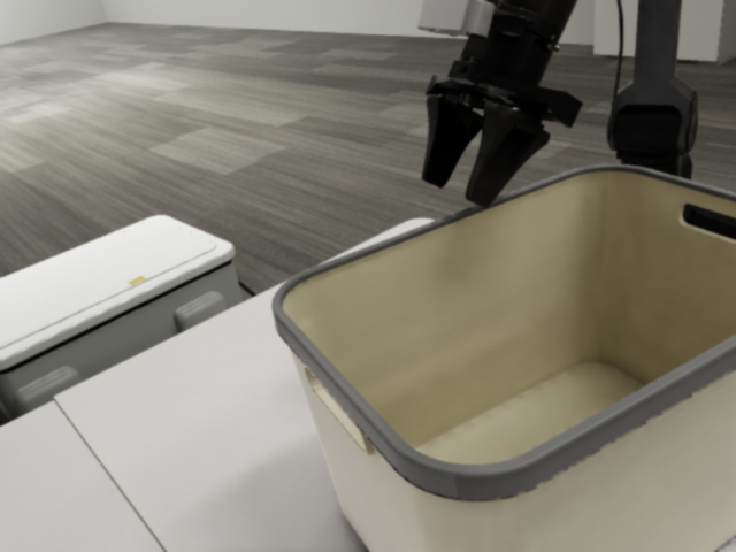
1. Let me know how far beyond pixel [627, 347] pixel [70, 359] sits along the viewing direction. Answer in centimetres. Roughly is fine. Answer in JSON.
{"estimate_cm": 106}
2. If you measured from the camera, how much farther would pixel [730, 213] be than pixel [642, 513]? Answer in centimetres. Roughly is fine. Answer in JSON.
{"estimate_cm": 13}
3. the depth at pixel [554, 537]? Answer in centimetres. Roughly is fine. Answer in JSON.
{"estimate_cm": 35}
4. which one closer to camera, pixel [721, 472] or pixel [512, 43]? Answer in JSON.
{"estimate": "pixel [721, 472]"}
5. Can you estimate how far pixel [721, 472] is from pixel [512, 43]? Answer in centimetres. Roughly is fine. Answer in JSON.
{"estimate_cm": 33}
6. Q: distance between pixel [730, 213] and pixel [627, 347]? Answer in centimetres. Roughly is fine. Answer in JSON.
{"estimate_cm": 18}
7. Measure how far pixel [70, 359] and pixel [642, 513] are from each other. Answer in centimetres. Roughly is fine. Answer in JSON.
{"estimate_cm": 162}
